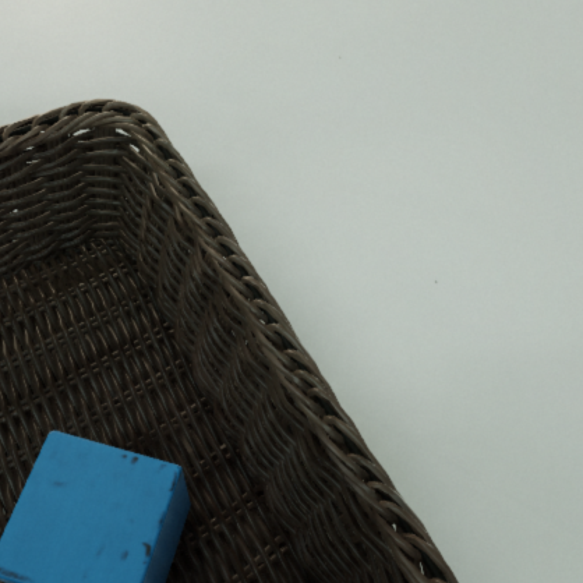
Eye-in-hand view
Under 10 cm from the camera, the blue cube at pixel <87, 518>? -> no
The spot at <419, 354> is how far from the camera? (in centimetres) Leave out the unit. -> 37.0
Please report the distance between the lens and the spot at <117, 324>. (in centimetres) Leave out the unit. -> 31.4
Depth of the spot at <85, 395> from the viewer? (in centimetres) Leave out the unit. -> 29.2
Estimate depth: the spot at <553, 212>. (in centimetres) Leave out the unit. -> 43.4
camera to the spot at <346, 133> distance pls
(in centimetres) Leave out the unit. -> 45.7
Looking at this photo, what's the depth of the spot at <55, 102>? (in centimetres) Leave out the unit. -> 45.2
